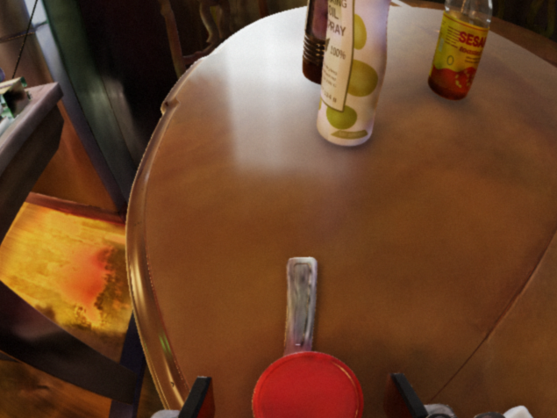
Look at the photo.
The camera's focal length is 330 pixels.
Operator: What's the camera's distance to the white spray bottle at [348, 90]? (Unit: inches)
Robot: The camera is 9.4 in from the white spray bottle at [348, 90].
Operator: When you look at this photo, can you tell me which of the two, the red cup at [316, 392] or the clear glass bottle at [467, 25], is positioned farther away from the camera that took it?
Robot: The clear glass bottle, by depth.
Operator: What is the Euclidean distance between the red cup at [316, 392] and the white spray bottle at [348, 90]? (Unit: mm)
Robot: ~209 mm
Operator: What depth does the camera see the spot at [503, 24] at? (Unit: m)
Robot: I'd estimate 0.625 m.
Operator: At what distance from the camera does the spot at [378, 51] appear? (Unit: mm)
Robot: Around 214 mm.
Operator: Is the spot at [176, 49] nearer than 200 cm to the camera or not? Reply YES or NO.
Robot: YES.
